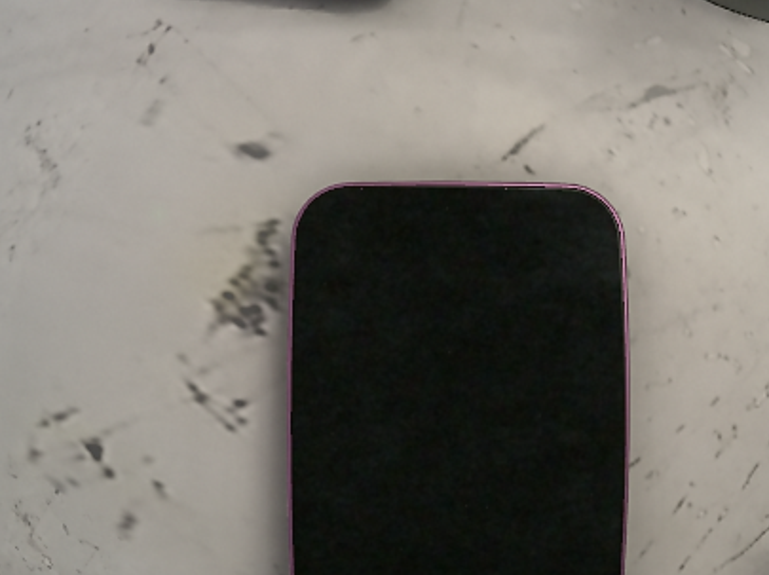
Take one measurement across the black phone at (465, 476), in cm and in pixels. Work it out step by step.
True size ≈ 7.1 cm
Endpoints: (287, 476), (628, 476)
Size in pixels = 628 − 287 = 341 px
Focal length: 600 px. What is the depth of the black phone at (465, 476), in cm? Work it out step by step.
Depth = focal length × true size ÷ size in pixels = 600 × 7.1 ÷ 341 = 12.5 cm
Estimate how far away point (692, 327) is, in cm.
13.3
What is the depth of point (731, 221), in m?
0.132
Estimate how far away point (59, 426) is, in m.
0.136
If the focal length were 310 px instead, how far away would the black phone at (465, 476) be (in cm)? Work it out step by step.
Depth = focal length × true size ÷ size in pixels = 310 × 7.1 ÷ 341 = 6.5 cm
